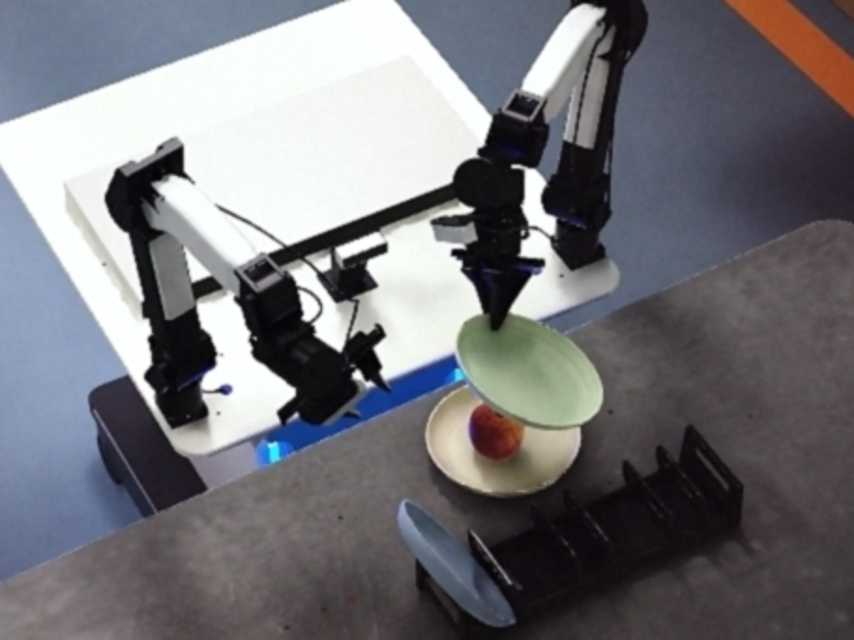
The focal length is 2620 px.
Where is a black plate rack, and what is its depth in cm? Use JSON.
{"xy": [583, 549], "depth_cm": 324.2}
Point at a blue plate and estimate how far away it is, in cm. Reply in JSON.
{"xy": [465, 571], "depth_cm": 321.6}
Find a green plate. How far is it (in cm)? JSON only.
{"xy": [530, 393], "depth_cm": 320.8}
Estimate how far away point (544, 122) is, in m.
3.245
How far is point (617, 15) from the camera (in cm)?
333.2
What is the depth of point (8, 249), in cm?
478.6
